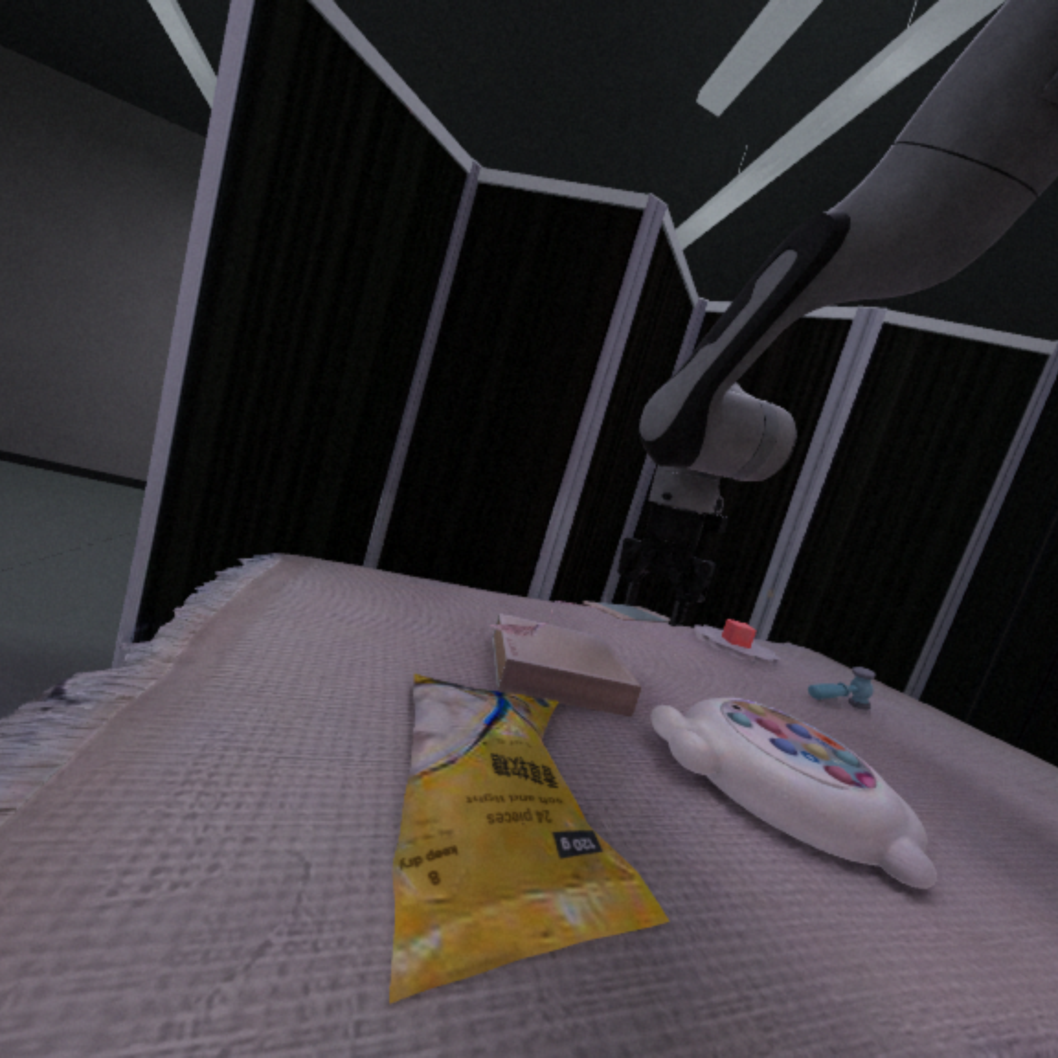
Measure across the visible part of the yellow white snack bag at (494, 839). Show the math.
Physical size: about 22.5 cm
Endpoints: (448, 681), (528, 956)
Size in the image = sqrt((528 - 448)^2 + (956 - 681)^2) = 286 px
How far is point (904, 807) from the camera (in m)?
0.399
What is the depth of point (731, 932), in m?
0.259
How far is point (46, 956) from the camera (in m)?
0.167
